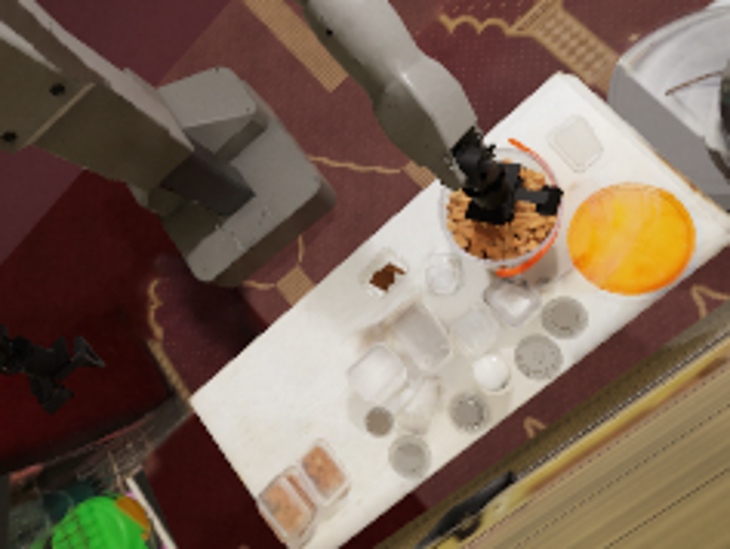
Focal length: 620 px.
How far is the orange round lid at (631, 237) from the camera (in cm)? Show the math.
Real span ≈ 20.8 cm
Endpoints: (631, 182), (631, 295)
Apparent span = 295 - 182 = 113 px
Distance from the camera = focal length · real span / apparent span = 620 · 20.8 / 113 = 114.1 cm
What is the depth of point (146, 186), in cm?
151.4
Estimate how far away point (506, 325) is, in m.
1.157
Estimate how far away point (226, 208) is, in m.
1.877
